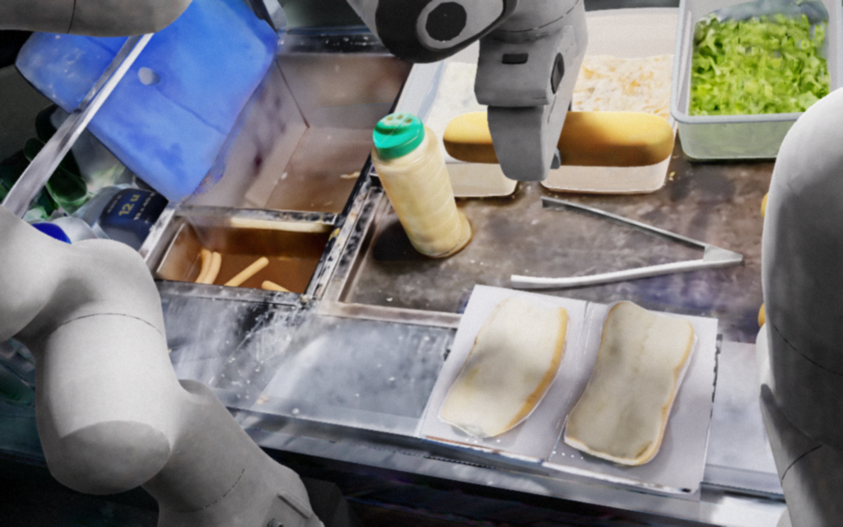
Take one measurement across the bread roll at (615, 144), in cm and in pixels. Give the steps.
Physical span ≈ 5.1 cm
Opposite edges: (615, 111), (615, 167)
Span in the image = 167 - 111 = 56 px
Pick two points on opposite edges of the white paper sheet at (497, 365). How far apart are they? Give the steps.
Physical span ≈ 16.1 cm
Opposite edges: (448, 356), (577, 382)
Span in the image = √((577 - 448)² + (382 - 356)²) = 132 px
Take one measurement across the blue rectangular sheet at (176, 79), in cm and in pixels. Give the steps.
Physical span ≈ 18.8 cm
Opposite edges: (140, 52), (234, 122)
Span in the image = √((234 - 140)² + (122 - 52)²) = 117 px
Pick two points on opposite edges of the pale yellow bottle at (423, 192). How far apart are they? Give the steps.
Physical span ≈ 8.1 cm
Opposite edges: (391, 205), (450, 182)
Span in the image = √((450 - 391)² + (205 - 182)²) = 63 px
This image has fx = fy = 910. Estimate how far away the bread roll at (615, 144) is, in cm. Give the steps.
Distance from the camera = focal length · physical span / span in the image = 910 · 5.1 / 56 = 82.9 cm
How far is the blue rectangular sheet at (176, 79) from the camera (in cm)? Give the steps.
Distance from the camera = focal length · physical span / span in the image = 910 · 18.8 / 117 = 146.2 cm
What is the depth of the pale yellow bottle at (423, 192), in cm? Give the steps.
Distance from the camera = focal length · physical span / span in the image = 910 · 8.1 / 63 = 117.0 cm
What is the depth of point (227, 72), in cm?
153.3
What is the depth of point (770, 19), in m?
1.282
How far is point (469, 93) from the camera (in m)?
1.443
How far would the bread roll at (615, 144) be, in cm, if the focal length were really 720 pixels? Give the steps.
Distance from the camera = focal length · physical span / span in the image = 720 · 5.1 / 56 = 65.6 cm
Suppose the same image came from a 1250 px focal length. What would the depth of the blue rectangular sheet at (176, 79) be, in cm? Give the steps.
Distance from the camera = focal length · physical span / span in the image = 1250 · 18.8 / 117 = 200.9 cm
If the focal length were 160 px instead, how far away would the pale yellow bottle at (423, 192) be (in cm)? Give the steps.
Distance from the camera = focal length · physical span / span in the image = 160 · 8.1 / 63 = 20.6 cm
